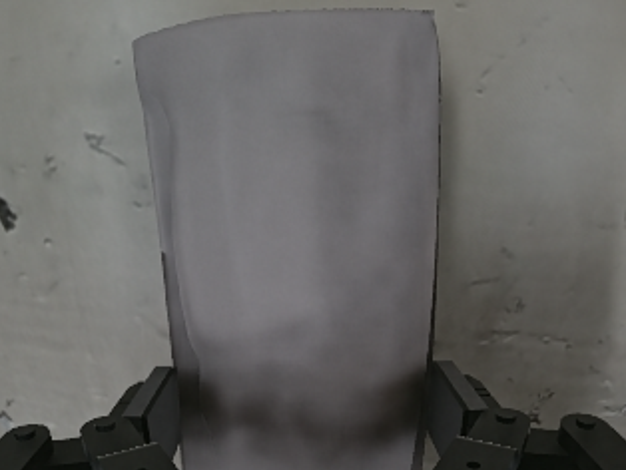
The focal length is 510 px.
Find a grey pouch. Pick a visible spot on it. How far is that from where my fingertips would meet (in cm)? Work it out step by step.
Where the fingertips would meet: pixel (304, 391), depth ~ 15.4 cm
Grey pouch: pixel (280, 259), depth ~ 12.9 cm
Forward = object depth - fingertip depth = 12.9 - 15.4 = -2.5 cm
Right of the fingertips ~ -0.6 cm
Down from the fingertips ~ -3.8 cm
Distance = sqrt(forward**2 + right**2 + down**2) = sqrt((-2.5)**2 + (-0.6)**2 + (-3.8)**2) = 4.6 cm
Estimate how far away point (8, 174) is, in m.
0.18
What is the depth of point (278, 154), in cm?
12.5
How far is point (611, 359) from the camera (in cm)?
20.2
